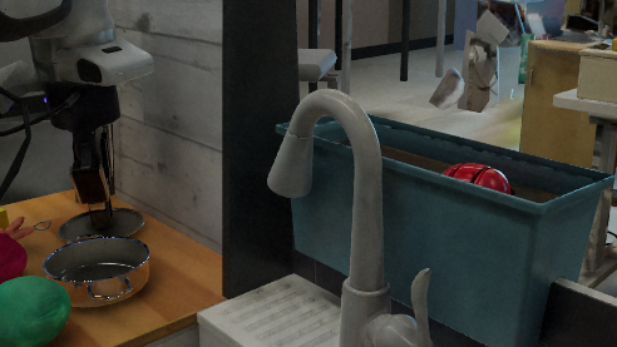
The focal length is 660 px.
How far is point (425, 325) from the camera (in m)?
0.459
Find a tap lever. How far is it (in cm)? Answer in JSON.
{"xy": [421, 283], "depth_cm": 45.3}
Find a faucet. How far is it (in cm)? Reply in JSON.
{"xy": [291, 172], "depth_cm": 53.2}
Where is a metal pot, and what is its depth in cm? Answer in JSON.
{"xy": [93, 274], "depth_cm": 66.9}
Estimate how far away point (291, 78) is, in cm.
62.5
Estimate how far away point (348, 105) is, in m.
0.470
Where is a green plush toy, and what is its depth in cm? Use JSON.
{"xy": [26, 328], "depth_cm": 51.6}
